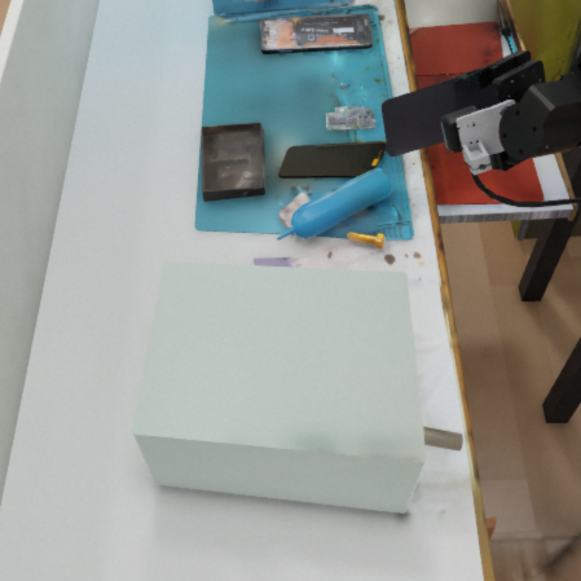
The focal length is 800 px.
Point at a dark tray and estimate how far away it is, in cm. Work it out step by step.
Pixel: (228, 158)
Opposite edges: (202, 162), (265, 160)
Apparent size = √((265 − 202)² + (162 − 160)²) = 63 px
True size ≈ 8.6 cm
Depth = focal length × true size ÷ apparent size = 800 × 8.6 ÷ 63 = 109.2 cm
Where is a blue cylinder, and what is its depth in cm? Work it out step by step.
Pixel: (321, 208)
Opposite edges: (278, 237), (387, 177)
Apparent size = √((387 − 278)² + (237 − 177)²) = 124 px
True size ≈ 16.0 cm
Depth = focal length × true size ÷ apparent size = 800 × 16.0 ÷ 124 = 103.2 cm
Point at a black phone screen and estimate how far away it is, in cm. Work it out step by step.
Pixel: (324, 166)
Opposite edges: (282, 164), (381, 158)
Apparent size = √((381 − 282)² + (164 − 158)²) = 99 px
True size ≈ 13.1 cm
Depth = focal length × true size ÷ apparent size = 800 × 13.1 ÷ 99 = 105.9 cm
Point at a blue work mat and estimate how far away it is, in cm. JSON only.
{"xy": [293, 79], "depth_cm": 116.7}
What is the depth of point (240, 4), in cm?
125.4
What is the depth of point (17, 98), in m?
0.909
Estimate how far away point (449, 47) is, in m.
1.242
